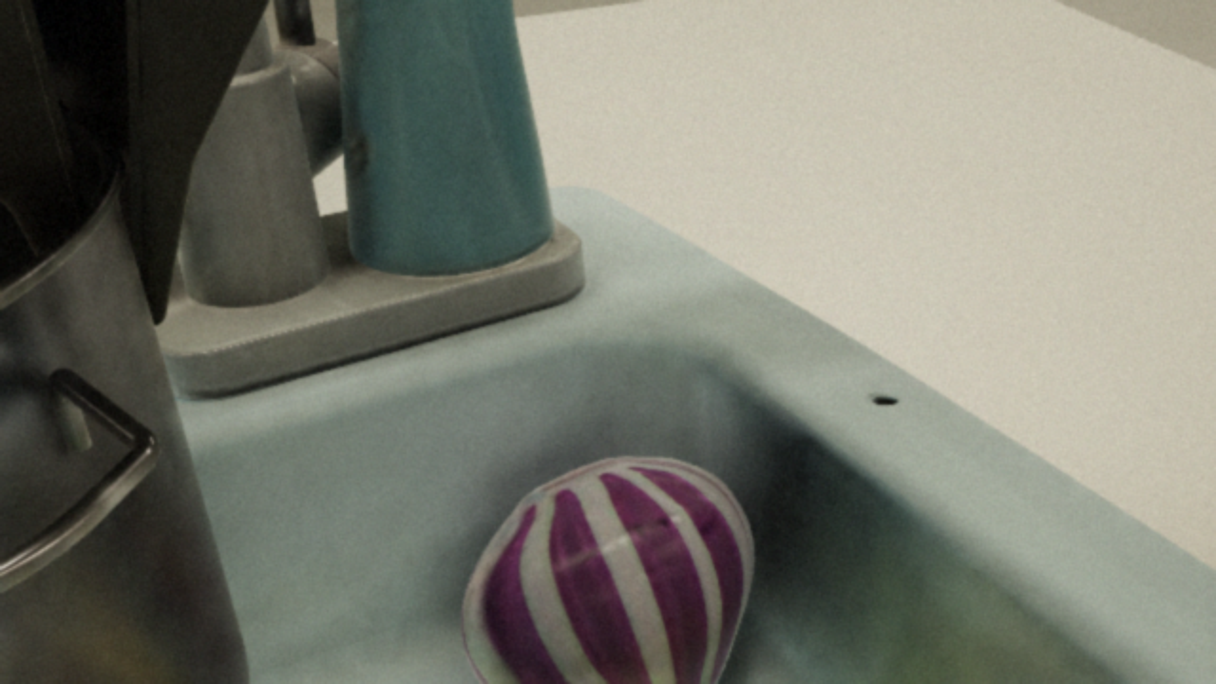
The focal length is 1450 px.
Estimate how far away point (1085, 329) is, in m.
0.490
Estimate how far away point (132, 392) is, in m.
0.145
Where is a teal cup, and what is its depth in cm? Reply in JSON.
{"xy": [443, 61], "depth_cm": 26.6}
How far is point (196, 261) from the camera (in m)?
0.273
